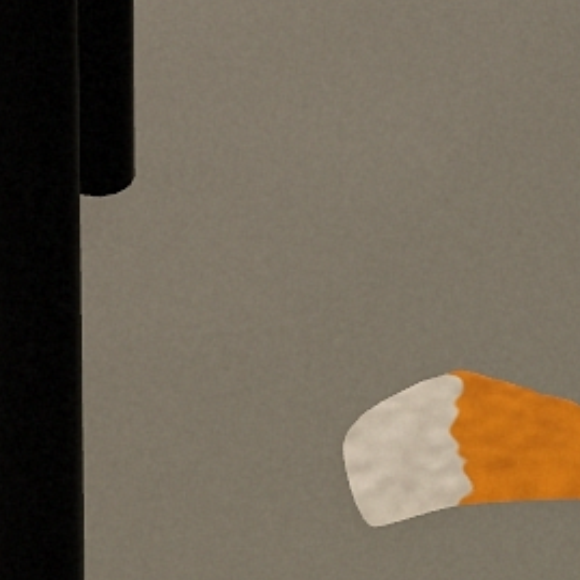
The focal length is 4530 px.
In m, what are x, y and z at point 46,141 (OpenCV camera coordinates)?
(-0.048, -0.030, 0.899)

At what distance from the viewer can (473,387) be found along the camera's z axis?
1.330m

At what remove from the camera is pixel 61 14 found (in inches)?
34.87

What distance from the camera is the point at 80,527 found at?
96.4 centimetres

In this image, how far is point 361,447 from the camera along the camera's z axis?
51.62 inches

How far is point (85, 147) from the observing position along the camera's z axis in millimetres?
1409

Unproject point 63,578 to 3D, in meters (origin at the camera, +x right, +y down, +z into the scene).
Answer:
(-0.048, 0.062, 0.965)

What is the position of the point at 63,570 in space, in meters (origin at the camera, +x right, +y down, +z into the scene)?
(-0.048, 0.060, 0.963)

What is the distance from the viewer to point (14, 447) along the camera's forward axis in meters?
0.942

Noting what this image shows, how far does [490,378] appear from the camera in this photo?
133.8 cm

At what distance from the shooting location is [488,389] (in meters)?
1.329

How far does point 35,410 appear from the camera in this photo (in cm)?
93.6
